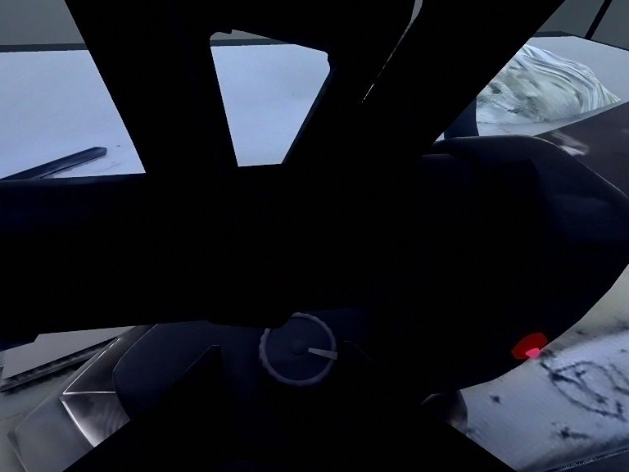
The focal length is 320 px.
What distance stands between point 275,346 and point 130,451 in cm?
5.8

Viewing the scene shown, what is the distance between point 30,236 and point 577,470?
1.800 feet

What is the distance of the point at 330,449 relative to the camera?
0.10 meters

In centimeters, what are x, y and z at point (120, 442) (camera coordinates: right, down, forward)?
(-3.5, 3.7, 5.5)

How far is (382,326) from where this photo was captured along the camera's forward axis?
122 millimetres

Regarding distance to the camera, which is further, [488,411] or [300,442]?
[488,411]

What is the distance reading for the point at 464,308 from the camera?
7.9 centimetres

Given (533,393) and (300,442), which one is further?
(533,393)

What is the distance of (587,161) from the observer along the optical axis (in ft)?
1.07

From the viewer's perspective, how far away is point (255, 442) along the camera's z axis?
0.10 metres

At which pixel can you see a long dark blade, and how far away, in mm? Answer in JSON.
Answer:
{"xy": [33, 173], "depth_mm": 272}

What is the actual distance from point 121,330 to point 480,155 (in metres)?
0.18

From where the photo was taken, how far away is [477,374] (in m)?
0.10

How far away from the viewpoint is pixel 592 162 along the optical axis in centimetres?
32.6

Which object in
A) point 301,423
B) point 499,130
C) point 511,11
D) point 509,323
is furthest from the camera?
point 499,130

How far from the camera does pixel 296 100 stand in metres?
0.43

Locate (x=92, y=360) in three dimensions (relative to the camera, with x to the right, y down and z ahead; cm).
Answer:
(-8.7, 4.9, 12.0)

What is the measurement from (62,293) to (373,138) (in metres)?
0.06
